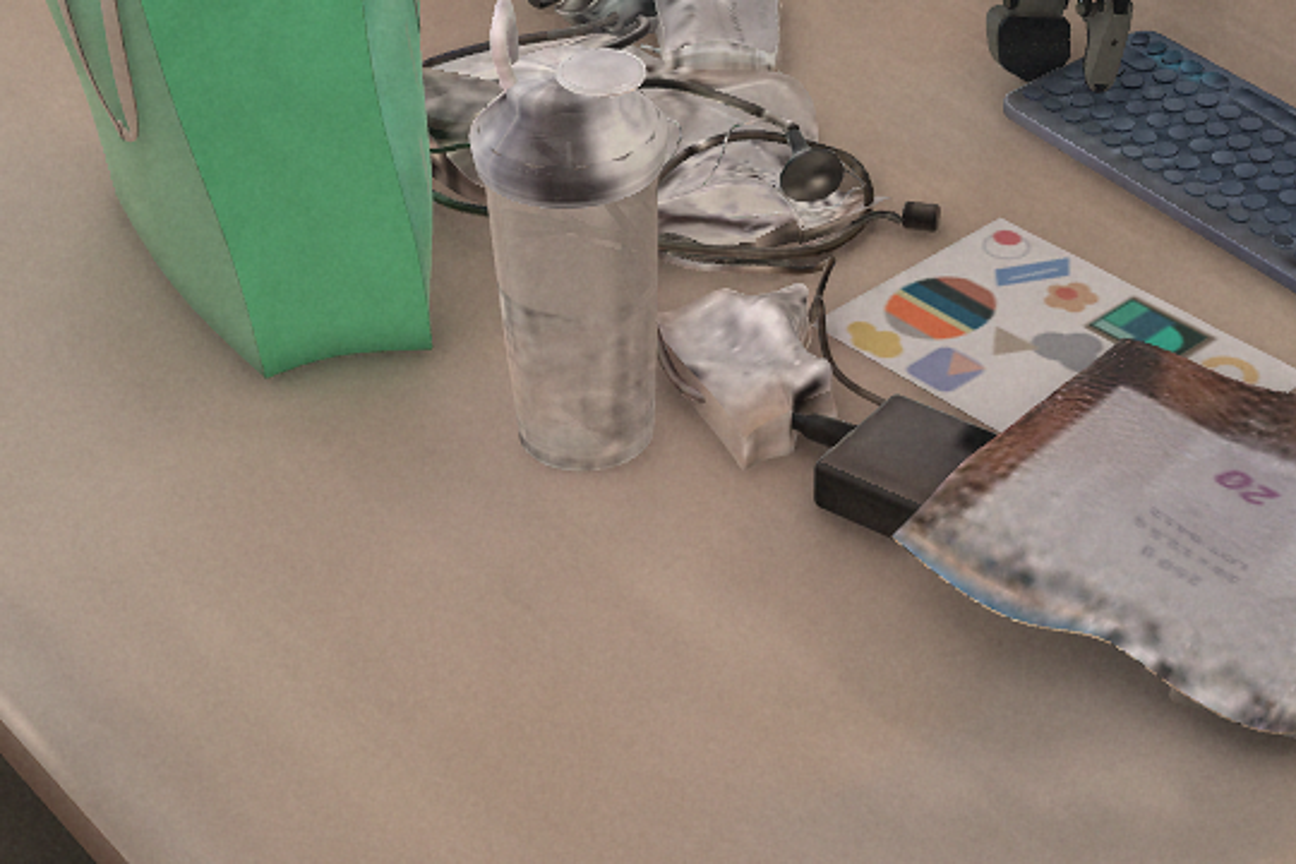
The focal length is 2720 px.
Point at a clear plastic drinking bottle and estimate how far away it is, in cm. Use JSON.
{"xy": [558, 385], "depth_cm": 135.3}
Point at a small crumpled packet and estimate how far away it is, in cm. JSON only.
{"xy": [778, 373], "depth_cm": 141.2}
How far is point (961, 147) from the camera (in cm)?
164.2
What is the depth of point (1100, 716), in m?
1.244
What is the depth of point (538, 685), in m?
1.264
